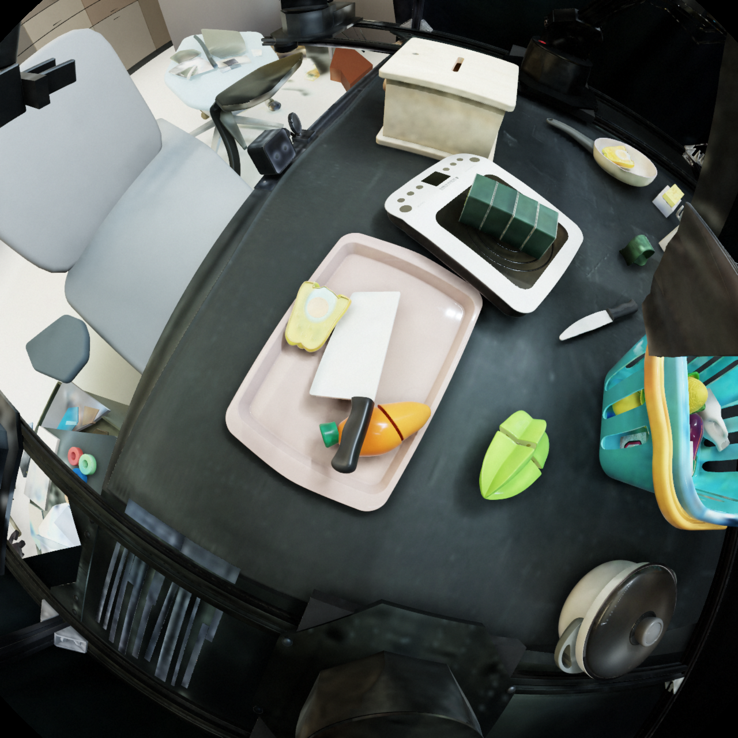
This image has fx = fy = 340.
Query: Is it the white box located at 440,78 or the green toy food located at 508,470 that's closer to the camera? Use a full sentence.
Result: From the camera's viewpoint, the closer of the white box located at 440,78 and the green toy food located at 508,470 is the green toy food.
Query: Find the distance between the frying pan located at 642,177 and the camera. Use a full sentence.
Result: The picture puts the frying pan located at 642,177 at a depth of 33.0 cm.
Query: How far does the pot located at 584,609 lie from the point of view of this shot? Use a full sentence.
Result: The camera is separated from the pot located at 584,609 by 19.2 cm.
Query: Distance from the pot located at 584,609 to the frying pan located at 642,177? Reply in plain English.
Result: Straight-line distance, the frying pan located at 642,177 to the pot located at 584,609: 55.2 cm.
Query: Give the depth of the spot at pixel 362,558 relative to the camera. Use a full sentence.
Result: Seen from the camera, the spot at pixel 362,558 lies at a depth of 24.5 cm.
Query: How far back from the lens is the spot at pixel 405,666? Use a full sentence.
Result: The distance from the camera to the spot at pixel 405,666 is 17.2 cm.
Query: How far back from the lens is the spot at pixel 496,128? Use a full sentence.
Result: The picture puts the spot at pixel 496,128 at a depth of 29.3 cm.
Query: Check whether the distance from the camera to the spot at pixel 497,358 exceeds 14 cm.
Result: yes
